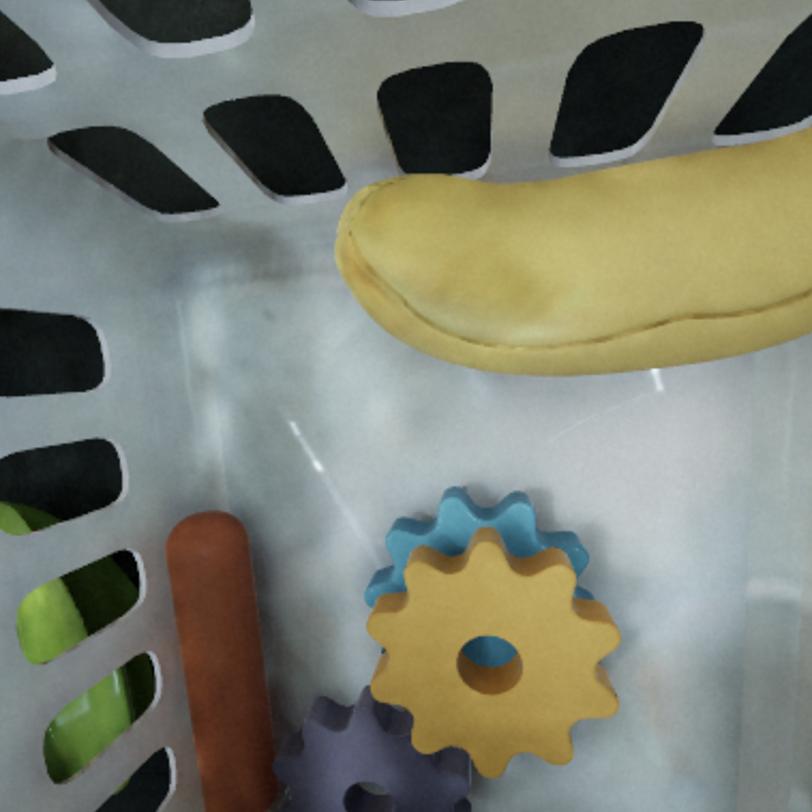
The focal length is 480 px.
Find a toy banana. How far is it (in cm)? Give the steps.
Location: (727, 256)
Edge pixels: (695, 152), (734, 355)
Span in pixels = √((734 - 695)² + (355 - 152)²) = 207 px
Actual span ≈ 3.1 cm
Depth = focal length × actual span / span in pixels = 480 × 3.1 / 207 = 7.2 cm
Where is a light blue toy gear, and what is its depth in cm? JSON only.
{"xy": [519, 528], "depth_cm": 10.3}
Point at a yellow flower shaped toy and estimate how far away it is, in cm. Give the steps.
Location: (549, 637)
Edge pixels: (409, 552), (574, 753)
Span in pixels = √((574 - 409)² + (753 - 552)²) = 260 px
Actual span ≈ 5.3 cm
Depth = focal length × actual span / span in pixels = 480 × 5.3 / 260 = 9.8 cm
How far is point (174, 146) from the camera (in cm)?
7.2
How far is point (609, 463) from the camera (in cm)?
10.7
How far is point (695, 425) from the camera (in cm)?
10.4
